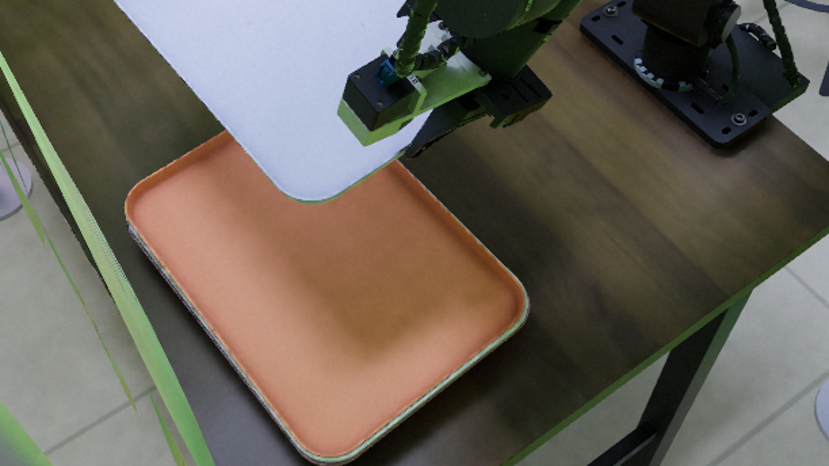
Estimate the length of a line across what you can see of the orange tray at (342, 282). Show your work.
True size ≈ 22.1 cm
Opposite edges: (217, 338), (420, 182)
Size in the image = √((420 − 217)² + (338 − 182)²) = 256 px
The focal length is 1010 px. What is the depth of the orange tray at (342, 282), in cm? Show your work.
Distance from the camera = focal length × true size ÷ size in the image = 1010 × 22.1 ÷ 256 = 87.2 cm
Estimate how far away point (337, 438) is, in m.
0.764
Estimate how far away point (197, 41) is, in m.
0.803
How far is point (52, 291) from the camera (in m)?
1.731
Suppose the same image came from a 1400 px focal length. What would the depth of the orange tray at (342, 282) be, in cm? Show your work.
Distance from the camera = focal length × true size ÷ size in the image = 1400 × 22.1 ÷ 256 = 120.9 cm
